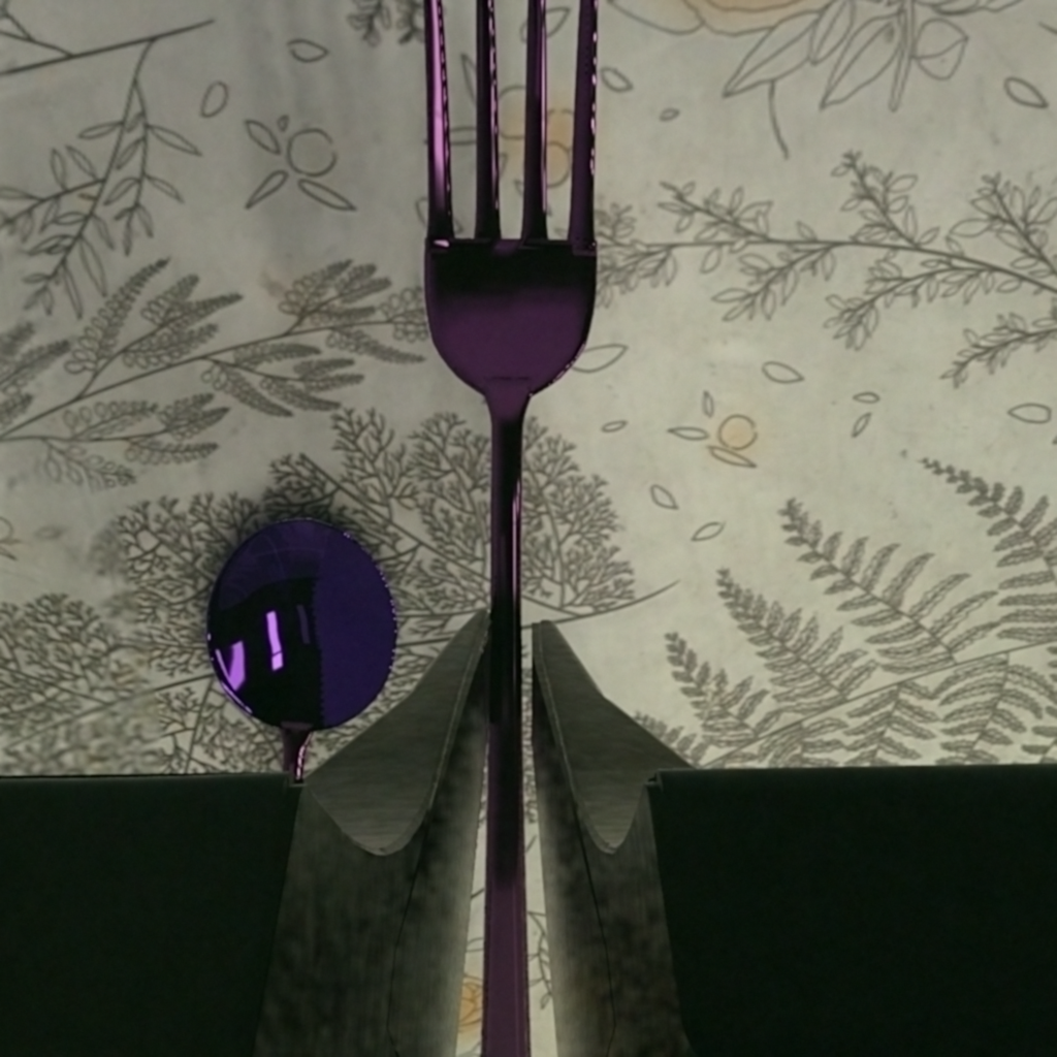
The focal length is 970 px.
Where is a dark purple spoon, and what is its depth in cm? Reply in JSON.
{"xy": [306, 617], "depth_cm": 20.4}
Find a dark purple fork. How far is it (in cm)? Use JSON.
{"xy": [539, 331], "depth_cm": 13.5}
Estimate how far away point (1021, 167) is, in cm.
17.7
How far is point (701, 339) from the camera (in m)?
0.187
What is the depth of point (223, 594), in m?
0.196
